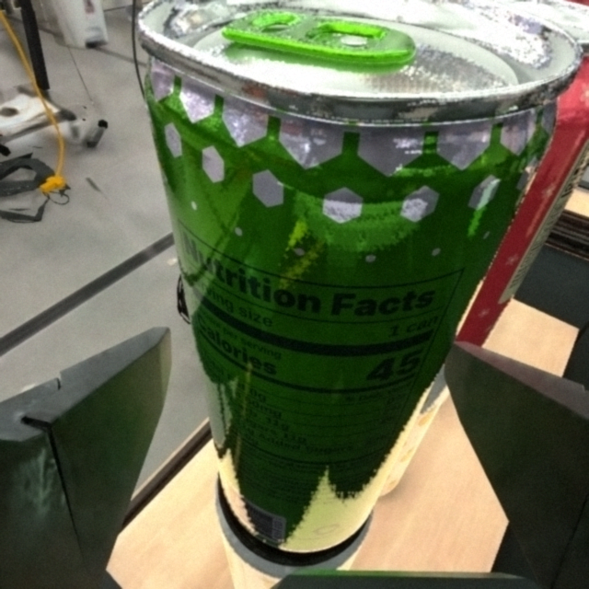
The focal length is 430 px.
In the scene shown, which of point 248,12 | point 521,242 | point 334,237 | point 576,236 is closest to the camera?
point 334,237

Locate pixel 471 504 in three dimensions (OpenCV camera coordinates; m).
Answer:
(0.121, 0.144, 0.293)

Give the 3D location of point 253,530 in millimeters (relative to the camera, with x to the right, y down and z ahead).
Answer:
(-12, 68, 124)

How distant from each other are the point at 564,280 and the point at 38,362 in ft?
4.877

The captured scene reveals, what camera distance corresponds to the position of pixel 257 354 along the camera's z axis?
2.44 inches

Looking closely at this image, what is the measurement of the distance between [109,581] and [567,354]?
400 millimetres

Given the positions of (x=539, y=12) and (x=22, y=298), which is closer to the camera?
(x=539, y=12)

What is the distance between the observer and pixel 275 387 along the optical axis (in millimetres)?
66

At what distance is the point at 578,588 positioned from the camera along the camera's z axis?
0.070 m

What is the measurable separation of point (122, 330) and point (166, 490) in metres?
1.329

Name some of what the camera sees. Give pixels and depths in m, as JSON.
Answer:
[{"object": "green can", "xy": [405, 115], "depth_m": 0.035}]

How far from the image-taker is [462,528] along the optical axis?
28.2 centimetres

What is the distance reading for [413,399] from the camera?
0.075 metres

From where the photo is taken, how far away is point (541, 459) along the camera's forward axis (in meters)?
0.077

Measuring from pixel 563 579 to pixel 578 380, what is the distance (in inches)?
16.75

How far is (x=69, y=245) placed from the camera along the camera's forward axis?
1830 millimetres

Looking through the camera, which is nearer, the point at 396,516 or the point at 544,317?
the point at 396,516

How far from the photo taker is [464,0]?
0.066 meters
